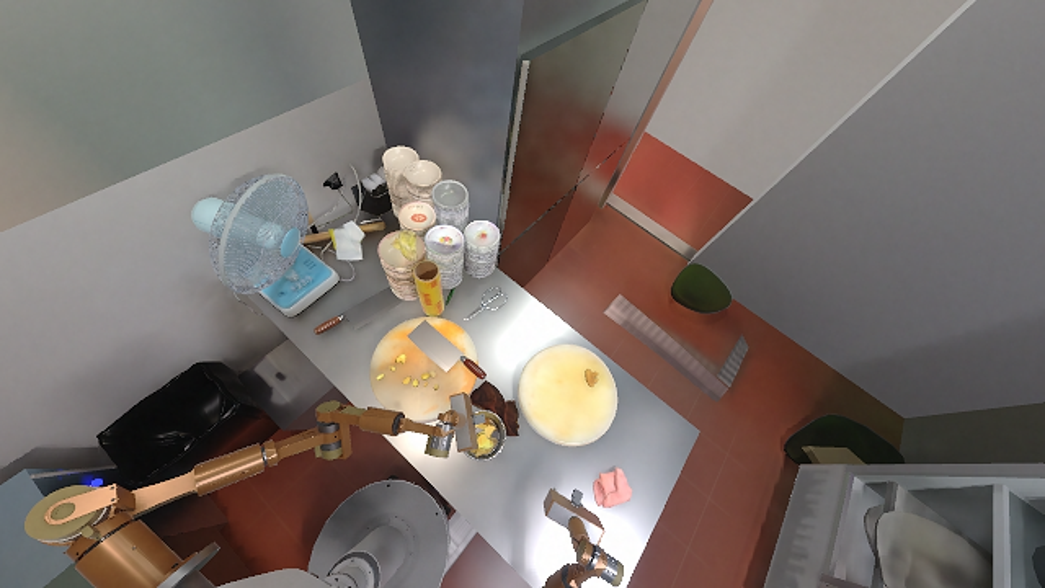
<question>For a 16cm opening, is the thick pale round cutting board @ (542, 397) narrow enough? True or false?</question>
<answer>false</answer>
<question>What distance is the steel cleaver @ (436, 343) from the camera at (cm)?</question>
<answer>122.6cm</answer>
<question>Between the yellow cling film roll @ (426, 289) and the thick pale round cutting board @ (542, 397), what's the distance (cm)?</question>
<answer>56.7cm</answer>
